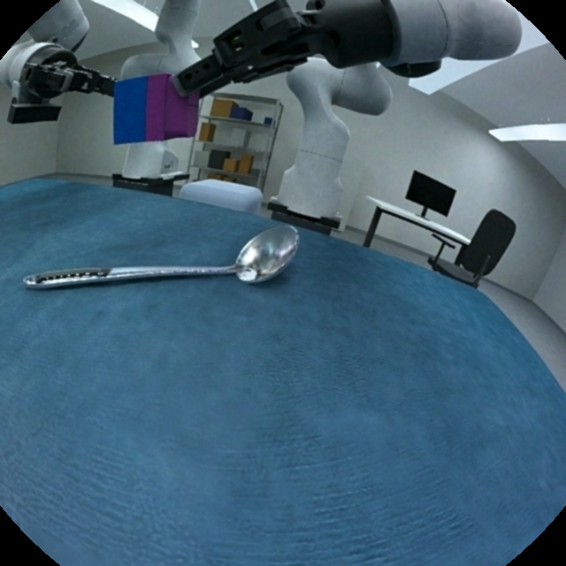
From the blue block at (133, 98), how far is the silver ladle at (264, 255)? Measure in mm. 213 mm
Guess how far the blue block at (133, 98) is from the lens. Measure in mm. 144 mm
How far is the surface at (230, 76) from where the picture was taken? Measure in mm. 163 mm
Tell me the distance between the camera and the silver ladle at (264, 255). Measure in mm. 276 mm
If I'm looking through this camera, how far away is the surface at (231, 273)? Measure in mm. 249 mm
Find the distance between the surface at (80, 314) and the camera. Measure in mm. 140 mm
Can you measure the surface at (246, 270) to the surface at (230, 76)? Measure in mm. 196 mm
